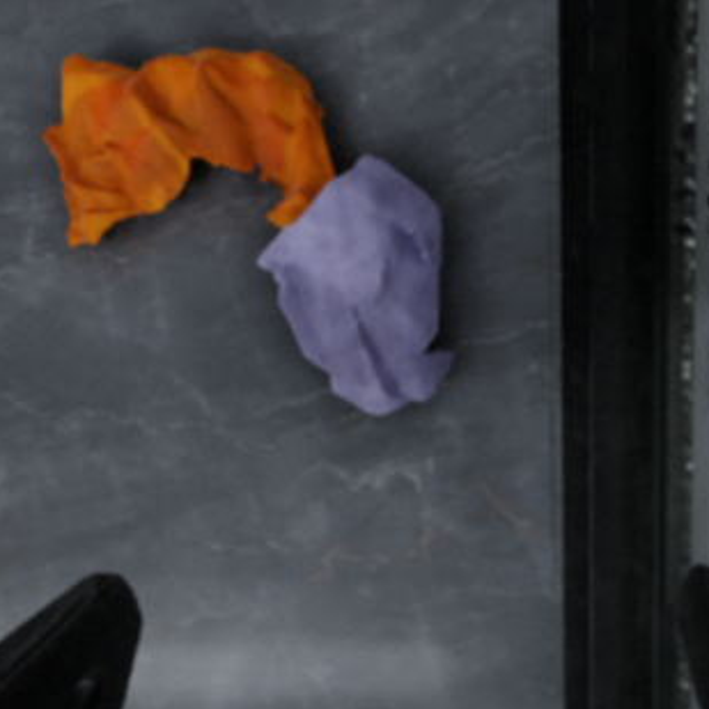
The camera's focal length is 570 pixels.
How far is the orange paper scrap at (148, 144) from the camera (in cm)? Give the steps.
Actual size ~ 7.9 cm
Opposite edges: (53, 153), (320, 129)
Size in the image = sqrt((320 - 53)**2 + (153 - 129)**2) = 268 px
Distance = focal length * actual size / size in the image = 570 * 7.9 / 268 = 16.8 cm
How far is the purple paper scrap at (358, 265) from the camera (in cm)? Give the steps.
Actual size ~ 6.2 cm
Opposite edges: (312, 203), (442, 377)
Size in the image = sqrt((442 - 312)**2 + (377 - 203)**2) = 217 px
Distance = focal length * actual size / size in the image = 570 * 6.2 / 217 = 16.3 cm
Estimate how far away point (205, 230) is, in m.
0.176
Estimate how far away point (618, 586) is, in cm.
21.4
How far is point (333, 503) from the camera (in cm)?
18.0
